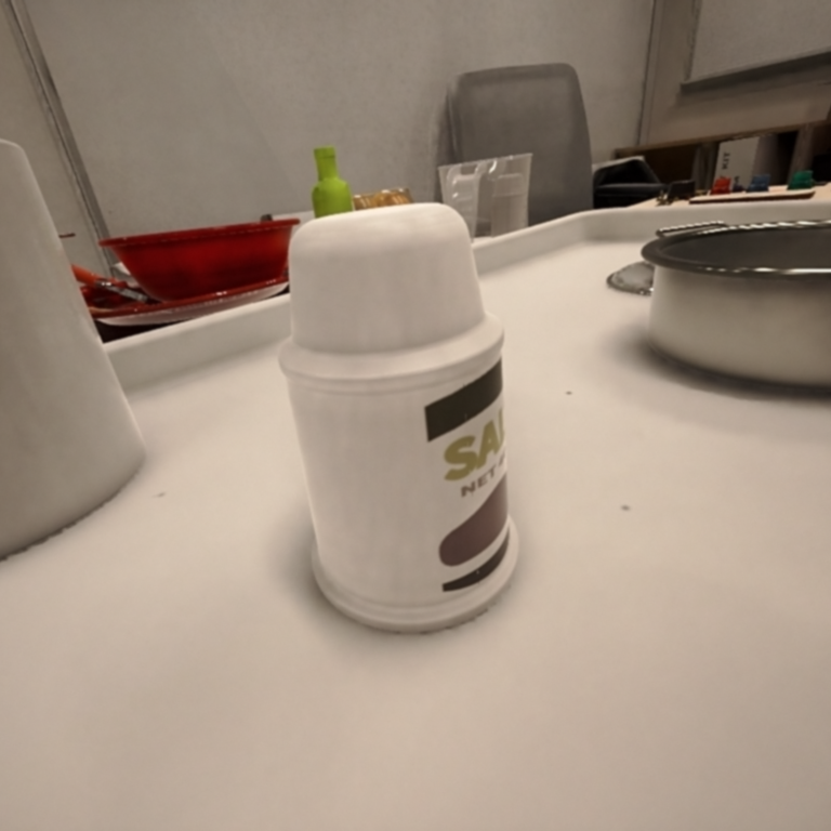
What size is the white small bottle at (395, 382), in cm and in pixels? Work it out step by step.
Physical span ≈ 7.1 cm
Endpoints: (374, 209), (426, 630)
Span in pixels = √((426 − 374)² + (630 − 209)²) = 424 px
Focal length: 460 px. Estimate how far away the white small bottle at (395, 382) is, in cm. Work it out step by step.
Distance = focal length × physical span / span in pixels = 460 × 7.1 / 424 = 7.7 cm
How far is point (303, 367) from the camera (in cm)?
7.0
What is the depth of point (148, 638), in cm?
9.0
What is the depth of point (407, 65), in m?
1.370
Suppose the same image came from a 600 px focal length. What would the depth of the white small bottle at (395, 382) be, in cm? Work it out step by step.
Distance = focal length × physical span / span in pixels = 600 × 7.1 / 424 = 10.0 cm
